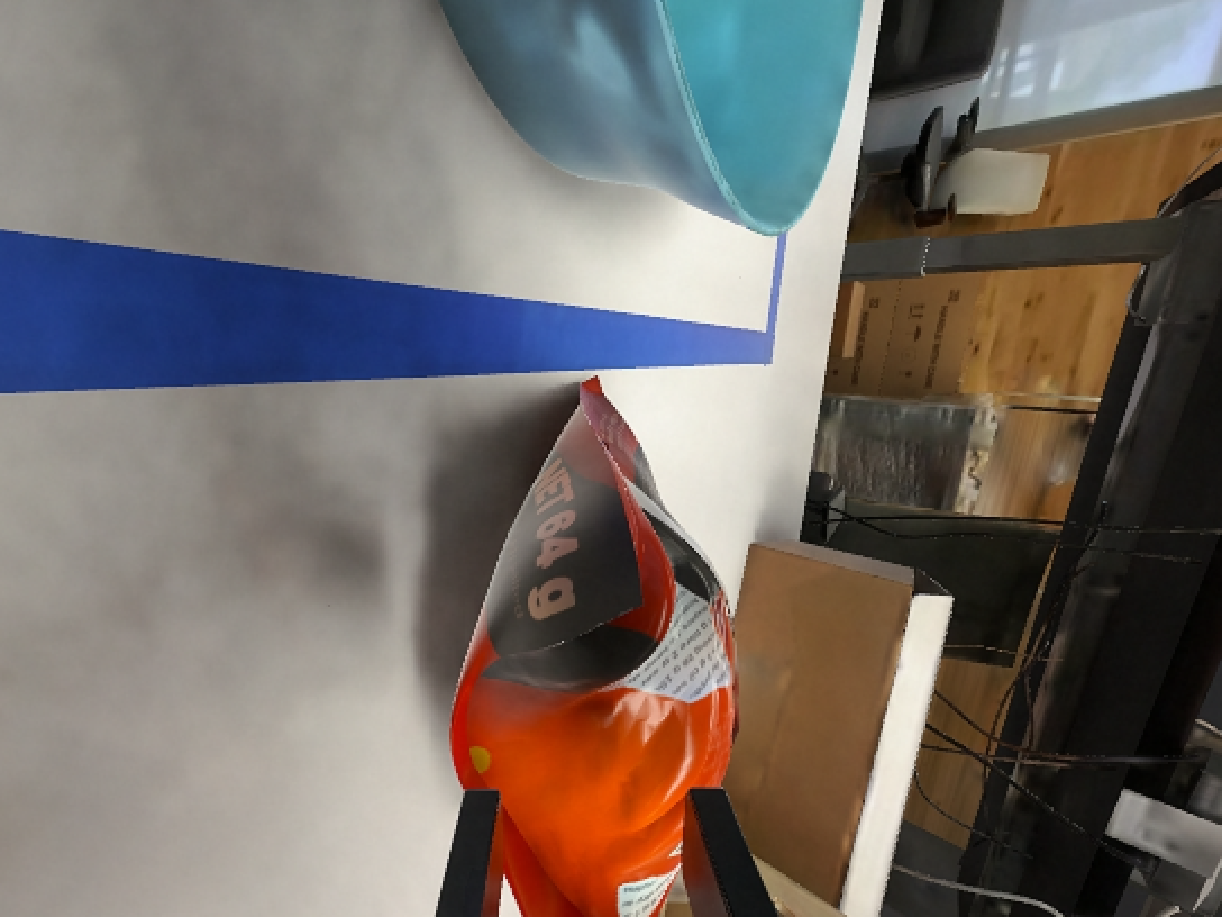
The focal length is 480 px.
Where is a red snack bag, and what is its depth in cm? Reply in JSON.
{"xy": [603, 670], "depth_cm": 9.0}
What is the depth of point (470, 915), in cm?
7.0
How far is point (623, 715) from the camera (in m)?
0.118
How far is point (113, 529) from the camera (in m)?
0.086
